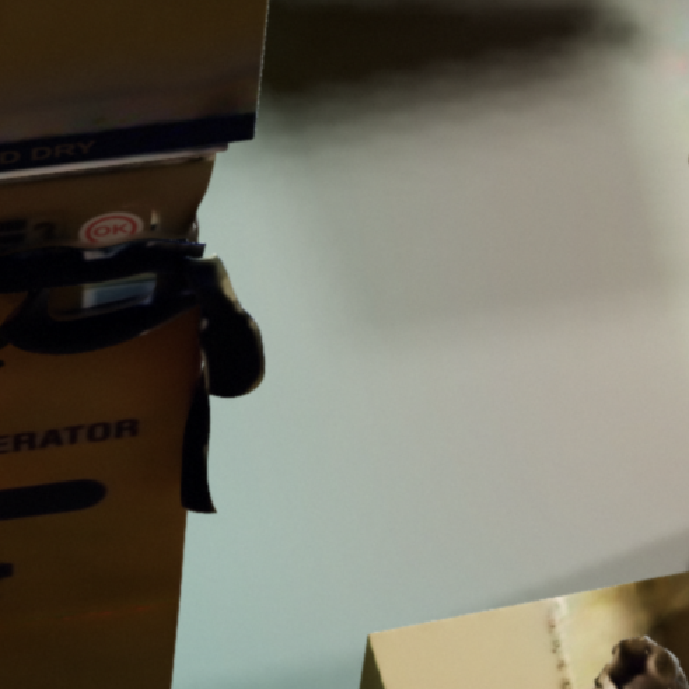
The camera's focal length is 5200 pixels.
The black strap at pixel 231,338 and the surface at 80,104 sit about 0.39 m from each other.
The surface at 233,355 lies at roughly 4.63 m from the camera.
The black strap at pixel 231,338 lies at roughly 4.60 m from the camera.
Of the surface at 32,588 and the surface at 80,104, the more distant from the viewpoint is the surface at 32,588.
